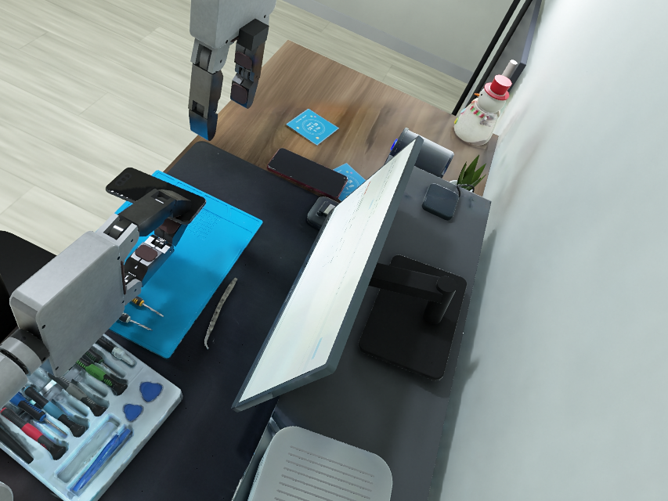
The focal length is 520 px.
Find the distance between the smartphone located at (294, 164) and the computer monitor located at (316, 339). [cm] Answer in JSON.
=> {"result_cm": 58.0}
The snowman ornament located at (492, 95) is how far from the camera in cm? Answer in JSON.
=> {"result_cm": 122.4}
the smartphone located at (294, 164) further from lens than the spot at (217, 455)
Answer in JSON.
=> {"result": true}
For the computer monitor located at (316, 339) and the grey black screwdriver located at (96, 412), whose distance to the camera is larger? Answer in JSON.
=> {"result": "grey black screwdriver"}
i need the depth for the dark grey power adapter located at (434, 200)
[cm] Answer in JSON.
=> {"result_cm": 87.9}
